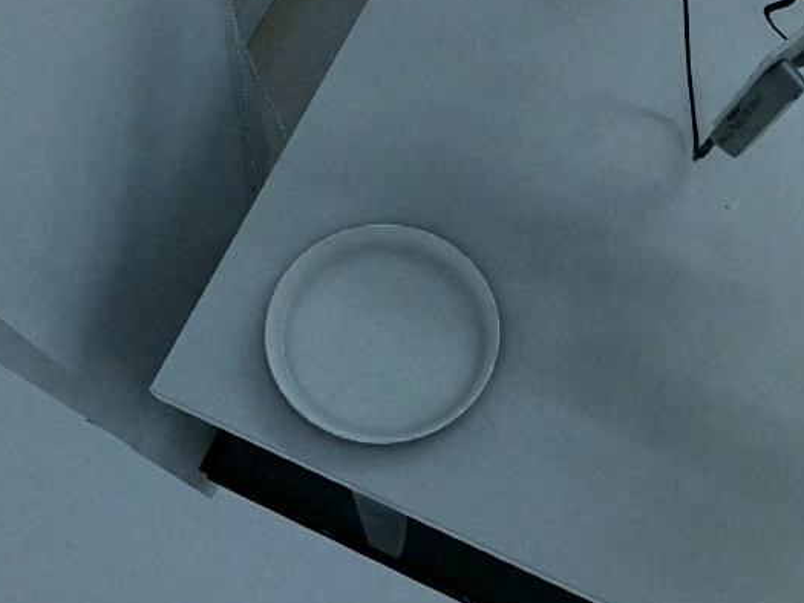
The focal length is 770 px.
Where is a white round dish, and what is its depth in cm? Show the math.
Position in the image: (377, 358)
Endpoints: (264, 334), (499, 334)
Apparent size = 499 - 264 = 235 px
Physical size ≈ 18.6 cm
Depth = focal length × physical size / apparent size = 770 × 18.6 / 235 = 60.9 cm
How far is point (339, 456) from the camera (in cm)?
60.1
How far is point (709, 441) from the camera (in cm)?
57.9
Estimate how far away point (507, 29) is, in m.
0.71
